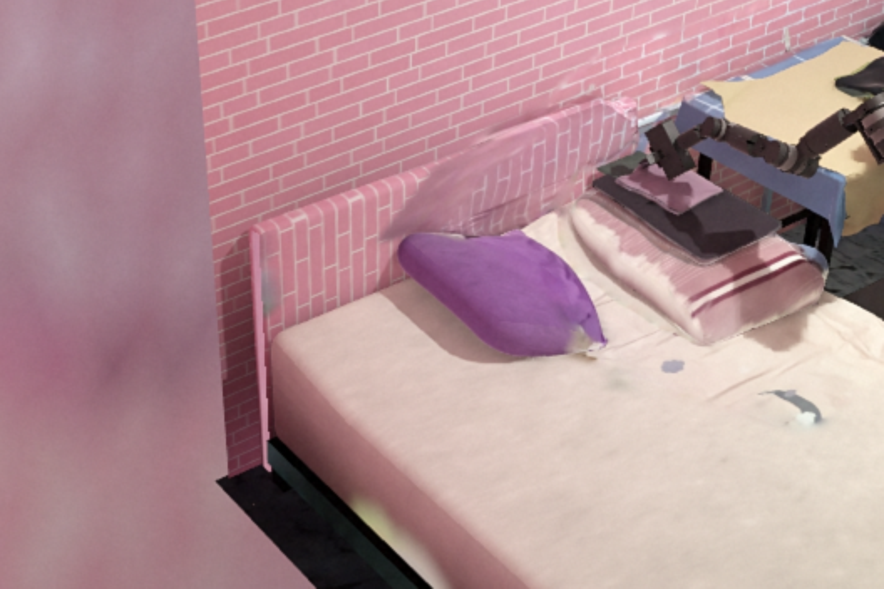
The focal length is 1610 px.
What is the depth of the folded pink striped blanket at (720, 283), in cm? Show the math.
Actual size ≈ 62.1 cm
Opposite edges: (591, 251), (810, 306)
Apparent size = √((810 − 591)² + (306 − 251)²) = 226 px
Distance from the camera = focal length × actual size ÷ apparent size = 1610 × 62.1 ÷ 226 = 442.4 cm
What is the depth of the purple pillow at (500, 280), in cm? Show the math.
Actual size ≈ 49.3 cm
Opposite edges: (449, 234), (580, 352)
Apparent size = √((580 − 449)² + (352 − 234)²) = 176 px
Distance from the camera = focal length × actual size ÷ apparent size = 1610 × 49.3 ÷ 176 = 451.0 cm
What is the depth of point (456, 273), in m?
4.32
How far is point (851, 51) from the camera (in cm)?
505.2
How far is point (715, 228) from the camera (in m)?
4.50
